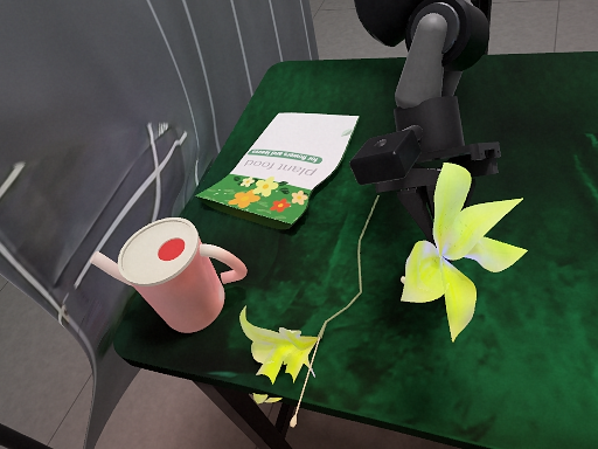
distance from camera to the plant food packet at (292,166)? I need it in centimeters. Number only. 74.5
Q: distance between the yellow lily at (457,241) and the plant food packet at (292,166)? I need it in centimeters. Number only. 39.4
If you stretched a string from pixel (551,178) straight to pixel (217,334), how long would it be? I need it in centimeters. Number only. 48.6
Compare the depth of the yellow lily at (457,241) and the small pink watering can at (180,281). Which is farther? small pink watering can
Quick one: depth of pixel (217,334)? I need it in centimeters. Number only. 60.4
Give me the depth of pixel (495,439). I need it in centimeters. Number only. 46.0
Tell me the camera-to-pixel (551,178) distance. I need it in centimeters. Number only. 64.3
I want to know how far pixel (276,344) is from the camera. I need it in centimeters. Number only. 55.2
